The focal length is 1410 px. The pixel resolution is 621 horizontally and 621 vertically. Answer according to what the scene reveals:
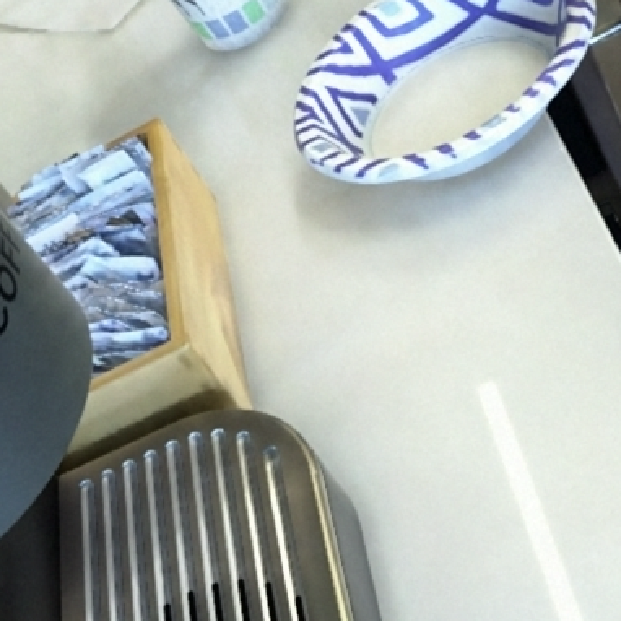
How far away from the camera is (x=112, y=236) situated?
2.169 ft

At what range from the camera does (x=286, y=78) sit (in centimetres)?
80.6

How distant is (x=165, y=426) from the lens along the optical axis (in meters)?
0.620

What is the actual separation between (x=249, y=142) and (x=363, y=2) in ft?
0.364

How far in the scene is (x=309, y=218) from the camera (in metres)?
0.714

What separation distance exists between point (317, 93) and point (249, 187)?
2.61 inches

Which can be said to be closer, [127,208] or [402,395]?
[402,395]

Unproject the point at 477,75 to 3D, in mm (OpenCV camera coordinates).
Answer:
(83, -117, 725)

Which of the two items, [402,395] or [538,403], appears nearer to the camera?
[538,403]

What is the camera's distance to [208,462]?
1.867ft

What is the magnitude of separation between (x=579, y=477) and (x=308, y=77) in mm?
283

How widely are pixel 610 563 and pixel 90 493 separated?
0.711 feet

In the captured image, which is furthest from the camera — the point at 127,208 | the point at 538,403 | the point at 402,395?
the point at 127,208

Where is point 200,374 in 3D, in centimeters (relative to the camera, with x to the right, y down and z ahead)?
(-4.7, 2.7, 60.3)

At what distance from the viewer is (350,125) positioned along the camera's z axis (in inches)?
28.53

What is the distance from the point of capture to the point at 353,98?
2.409ft

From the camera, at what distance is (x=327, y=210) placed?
0.711 meters

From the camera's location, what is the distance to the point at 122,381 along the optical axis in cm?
59.9

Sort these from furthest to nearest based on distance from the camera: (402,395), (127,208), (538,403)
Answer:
(127,208) > (402,395) > (538,403)

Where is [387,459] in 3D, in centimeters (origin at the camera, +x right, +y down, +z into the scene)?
(3.2, 6.1, 58.5)

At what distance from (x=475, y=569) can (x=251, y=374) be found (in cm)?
17.0

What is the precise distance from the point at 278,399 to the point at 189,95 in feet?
0.891
